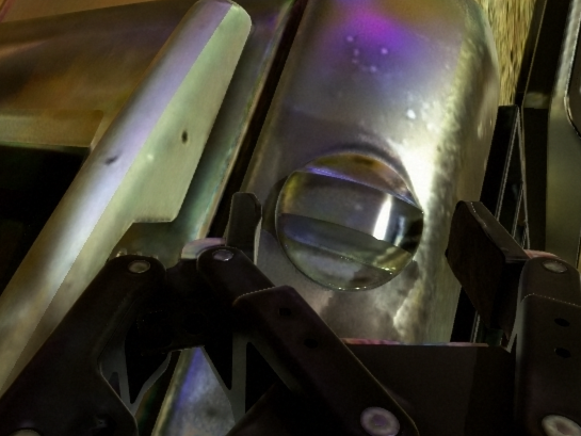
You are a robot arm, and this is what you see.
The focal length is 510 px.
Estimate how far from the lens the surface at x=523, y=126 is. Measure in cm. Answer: 44.5 centimeters
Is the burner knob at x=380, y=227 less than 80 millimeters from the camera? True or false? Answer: False
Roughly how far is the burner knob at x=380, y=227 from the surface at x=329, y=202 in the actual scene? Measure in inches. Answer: 0.7 inches
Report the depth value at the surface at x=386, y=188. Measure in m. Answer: 0.183 meters
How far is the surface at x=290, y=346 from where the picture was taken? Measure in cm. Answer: 8.4 centimeters
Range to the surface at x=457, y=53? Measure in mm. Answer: 211 millimeters
